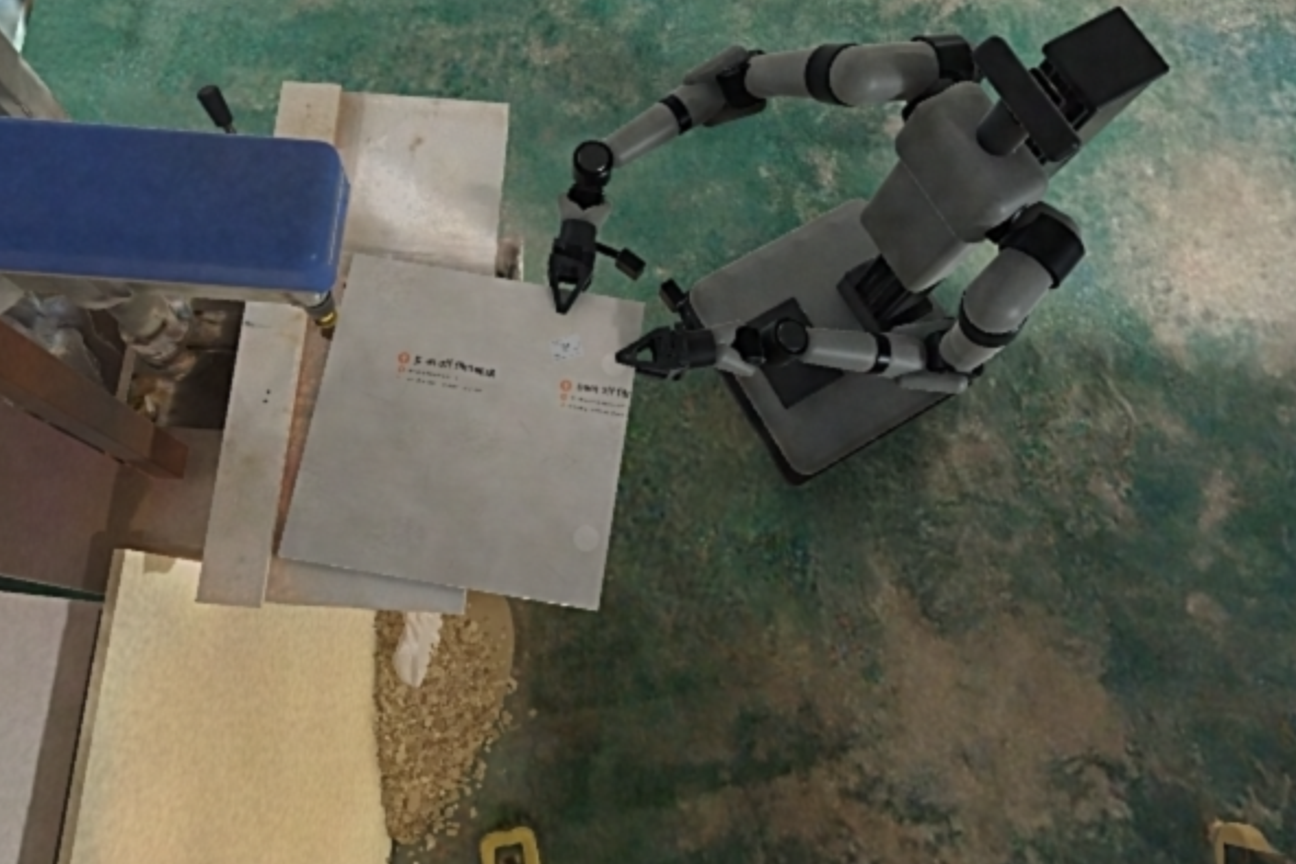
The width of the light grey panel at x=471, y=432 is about 0.4 m.
